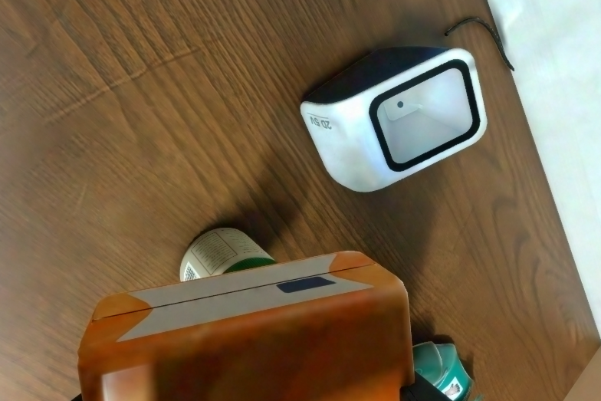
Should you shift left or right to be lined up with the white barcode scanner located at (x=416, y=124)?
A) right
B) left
A
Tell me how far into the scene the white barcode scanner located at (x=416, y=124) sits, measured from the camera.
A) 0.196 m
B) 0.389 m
B
